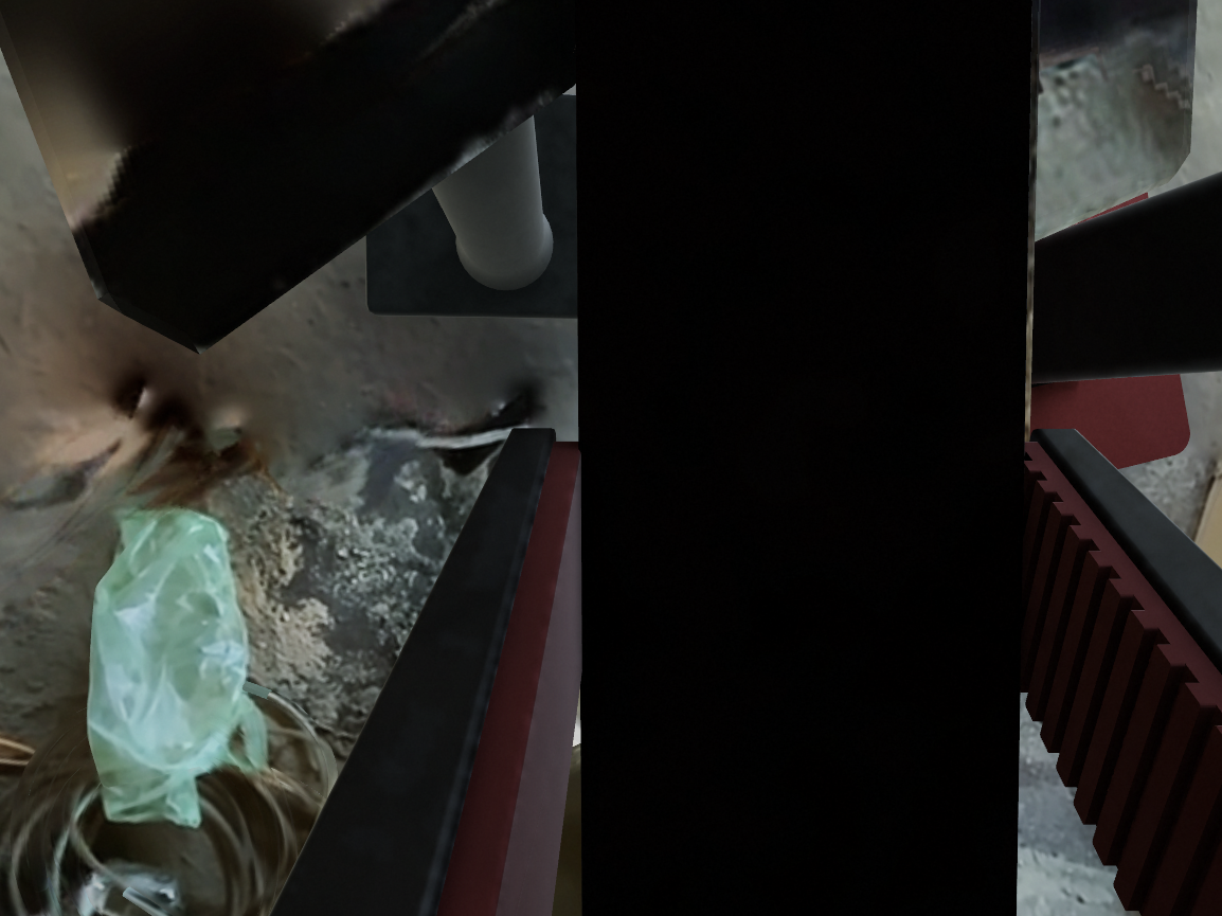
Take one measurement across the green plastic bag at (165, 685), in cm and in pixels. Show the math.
Real size: about 29.5 cm
Endpoints: (139, 531), (180, 770)
Size in pixels = sqrt((180 - 139)^2 + (770 - 531)^2) = 242 px
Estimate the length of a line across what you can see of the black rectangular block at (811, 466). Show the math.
Real size: about 4.5 cm
Endpoints: (581, 466), (1023, 466)
Size in pixels = 1023 - 581 = 442 px
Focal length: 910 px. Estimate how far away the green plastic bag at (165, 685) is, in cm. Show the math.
Depth = focal length * real size / size in pixels = 910 * 29.5 / 242 = 110.9 cm
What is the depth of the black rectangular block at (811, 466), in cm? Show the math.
Depth = focal length * real size / size in pixels = 910 * 4.5 / 442 = 9.3 cm
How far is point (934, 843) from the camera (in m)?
0.094
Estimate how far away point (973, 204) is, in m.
0.090
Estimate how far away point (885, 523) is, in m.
0.092
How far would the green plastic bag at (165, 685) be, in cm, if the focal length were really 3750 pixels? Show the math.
Depth = focal length * real size / size in pixels = 3750 * 29.5 / 242 = 457.1 cm
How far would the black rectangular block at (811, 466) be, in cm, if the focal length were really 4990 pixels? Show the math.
Depth = focal length * real size / size in pixels = 4990 * 4.5 / 442 = 50.8 cm
